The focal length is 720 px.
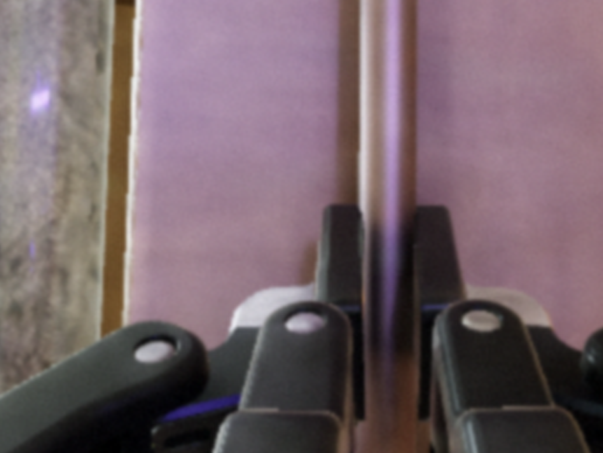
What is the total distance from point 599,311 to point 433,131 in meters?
0.063

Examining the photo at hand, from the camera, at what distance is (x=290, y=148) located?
0.156 metres

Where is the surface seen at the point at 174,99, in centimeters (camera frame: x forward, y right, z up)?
(15.0, -2.6, 2.6)

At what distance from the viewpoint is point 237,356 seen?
9.8cm

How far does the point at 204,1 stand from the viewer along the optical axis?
15.2 cm

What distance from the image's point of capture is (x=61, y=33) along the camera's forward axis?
0.671ft

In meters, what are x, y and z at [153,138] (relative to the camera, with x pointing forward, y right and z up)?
(0.148, -0.030, 0.018)

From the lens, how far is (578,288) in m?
0.174

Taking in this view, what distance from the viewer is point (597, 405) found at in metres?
0.085

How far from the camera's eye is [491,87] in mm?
169

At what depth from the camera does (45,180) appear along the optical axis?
203mm

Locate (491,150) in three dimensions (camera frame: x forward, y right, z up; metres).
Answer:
(0.169, 0.046, 0.018)

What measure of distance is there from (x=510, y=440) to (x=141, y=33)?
4.45 inches

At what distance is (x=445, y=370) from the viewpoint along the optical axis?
8.5 centimetres

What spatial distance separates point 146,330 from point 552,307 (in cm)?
11.2

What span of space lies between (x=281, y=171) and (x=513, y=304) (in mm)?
66
